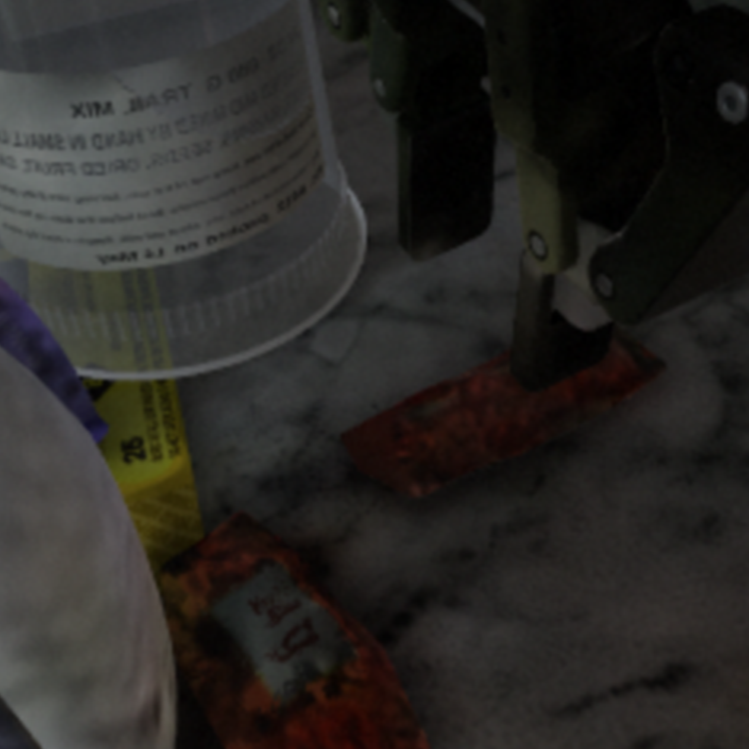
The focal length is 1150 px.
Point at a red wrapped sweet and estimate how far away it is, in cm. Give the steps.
Location: (294, 693)
Endpoints: (202, 707), (356, 621)
Size in the image = √((356 - 202)² + (707 - 621)²) = 176 px
Real size ≈ 3.5 cm
Distance = focal length · real size / size in the image = 1150 · 3.5 / 176 = 22.9 cm
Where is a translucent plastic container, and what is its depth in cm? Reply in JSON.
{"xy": [167, 33], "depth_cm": 25.0}
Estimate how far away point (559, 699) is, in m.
0.227
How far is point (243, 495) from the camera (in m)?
0.273
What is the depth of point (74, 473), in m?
0.156
